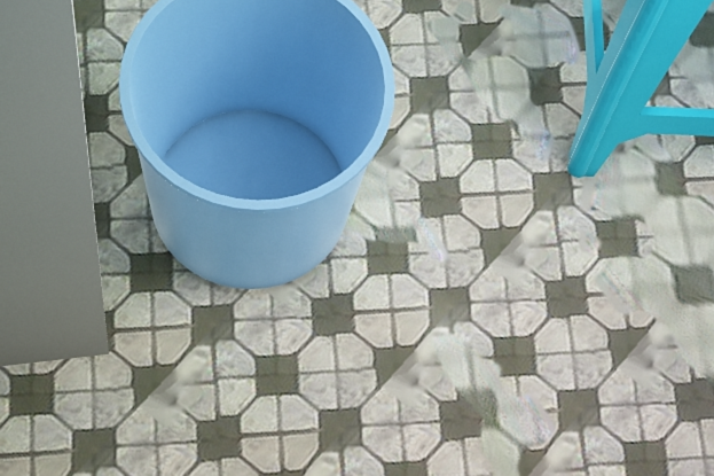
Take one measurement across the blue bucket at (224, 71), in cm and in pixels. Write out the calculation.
True size ≈ 25.5 cm
Opposite edges: (139, 160), (394, 84)
Size in pixels = √((394 - 139)² + (160 - 84)²) = 266 px
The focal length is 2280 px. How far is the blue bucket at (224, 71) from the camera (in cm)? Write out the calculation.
Depth = focal length × true size / size in pixels = 2280 × 25.5 / 266 = 218.6 cm
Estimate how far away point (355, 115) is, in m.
2.339
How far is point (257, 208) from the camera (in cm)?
213.1
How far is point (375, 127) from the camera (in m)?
2.236
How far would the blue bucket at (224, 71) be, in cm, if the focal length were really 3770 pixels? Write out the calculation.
Depth = focal length × true size / size in pixels = 3770 × 25.5 / 266 = 361.4 cm
